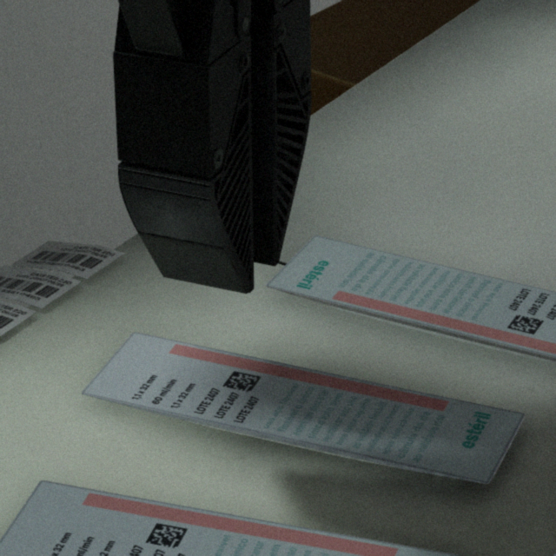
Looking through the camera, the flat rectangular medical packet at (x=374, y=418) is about 61.6 cm away.
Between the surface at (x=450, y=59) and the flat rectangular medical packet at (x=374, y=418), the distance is 26.8 cm.
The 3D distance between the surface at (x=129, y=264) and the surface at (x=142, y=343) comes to 6.4 cm.
